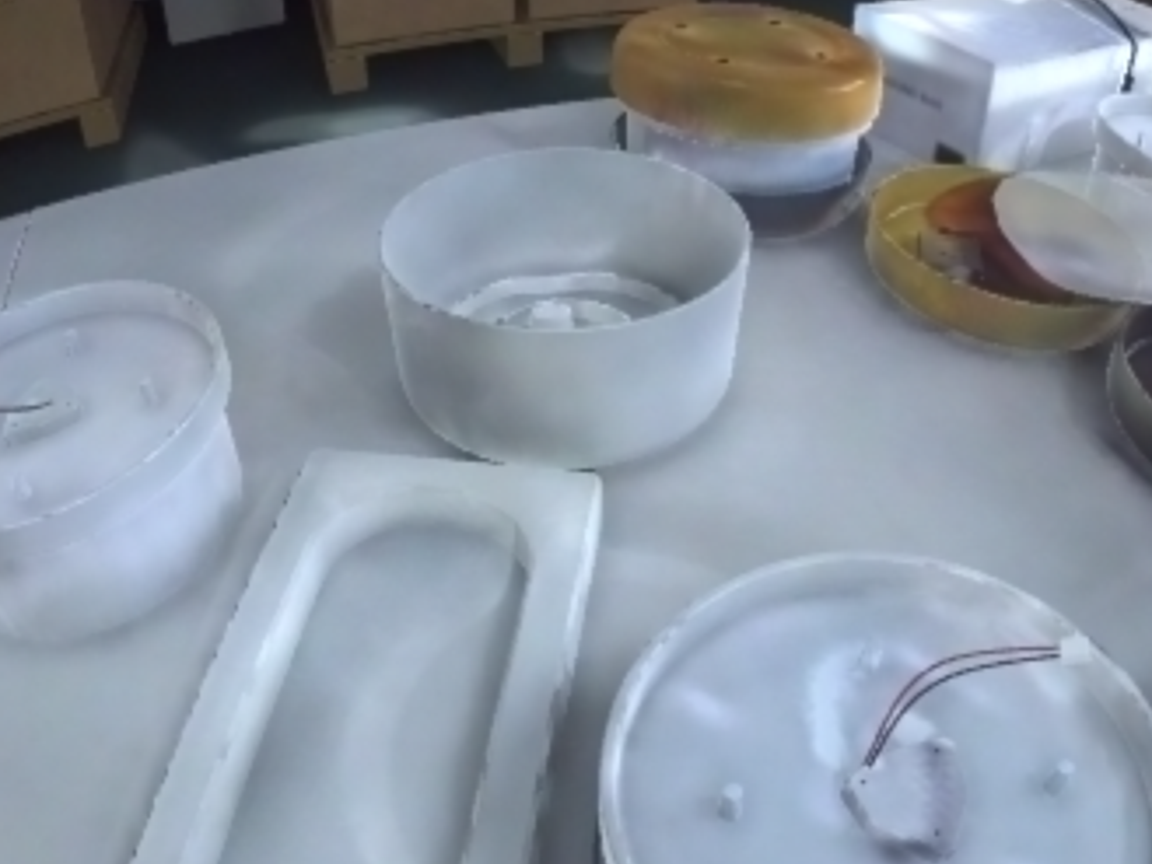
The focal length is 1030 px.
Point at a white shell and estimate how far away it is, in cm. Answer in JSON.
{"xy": [516, 250], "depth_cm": 55.2}
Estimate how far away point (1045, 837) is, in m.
0.274
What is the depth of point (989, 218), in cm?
65.8
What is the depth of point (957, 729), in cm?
30.0
